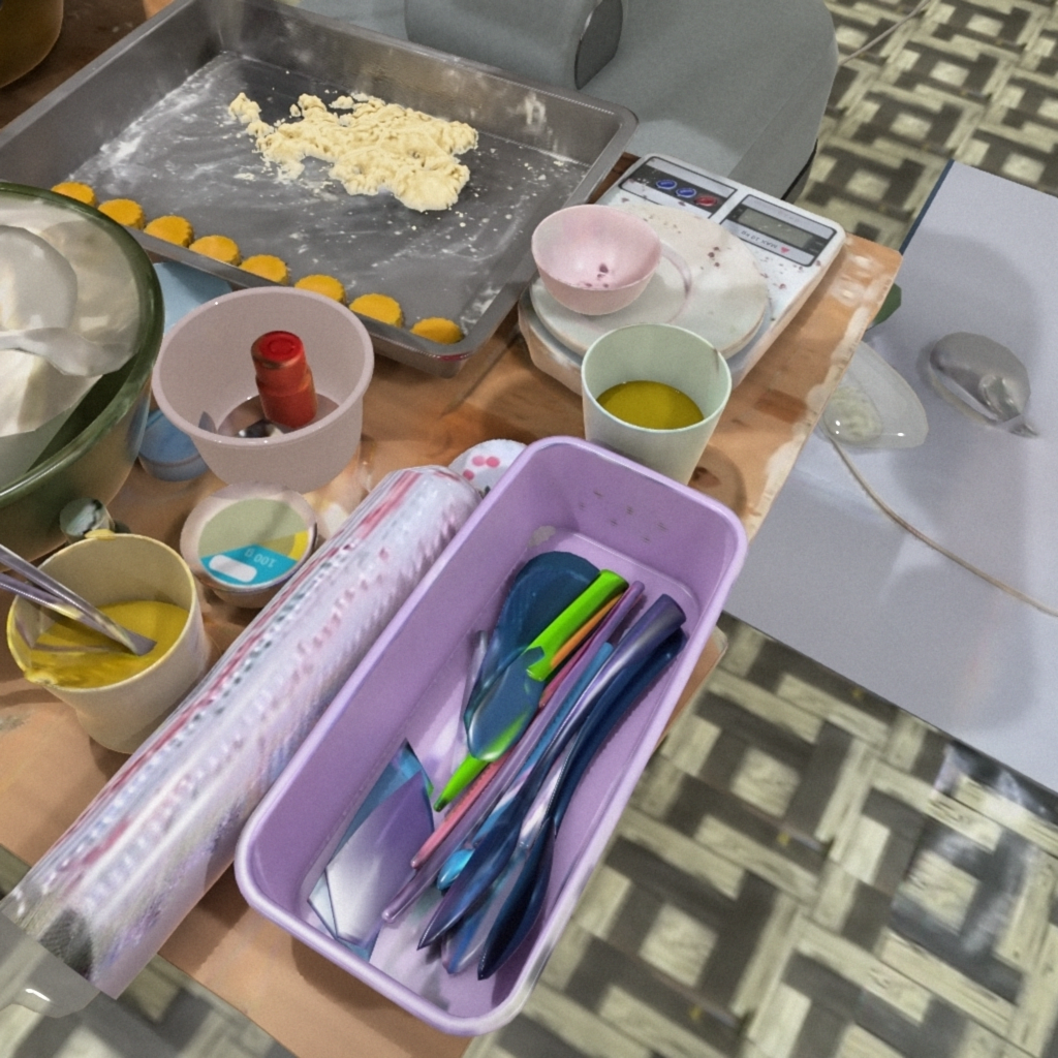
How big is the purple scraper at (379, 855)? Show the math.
Real span ≈ 7.9 cm
Opposite edges: (334, 925), (425, 786)
Apparent span = sqrt((425 - 334)^2 + (925 - 786)^2) = 166 px
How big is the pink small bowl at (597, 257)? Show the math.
Real span ≈ 8.5 cm
Opposite edges: (540, 276), (659, 236)
Apparent span = sqrt((659 - 540)^2 + (276 - 236)^2) = 126 px
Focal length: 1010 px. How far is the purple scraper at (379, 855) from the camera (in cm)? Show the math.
Depth = focal length * real span / apparent span = 1010 * 7.9 / 166 = 48.1 cm
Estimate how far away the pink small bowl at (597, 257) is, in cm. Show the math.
Depth = focal length * real span / apparent span = 1010 * 8.5 / 126 = 68.1 cm
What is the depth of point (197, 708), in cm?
47.8
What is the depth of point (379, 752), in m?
0.53
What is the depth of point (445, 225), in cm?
78.1
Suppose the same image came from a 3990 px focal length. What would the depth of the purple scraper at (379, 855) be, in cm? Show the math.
Depth = focal length * real span / apparent span = 3990 * 7.9 / 166 = 189.9 cm
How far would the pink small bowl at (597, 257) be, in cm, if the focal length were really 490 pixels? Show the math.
Depth = focal length * real span / apparent span = 490 * 8.5 / 126 = 33.1 cm
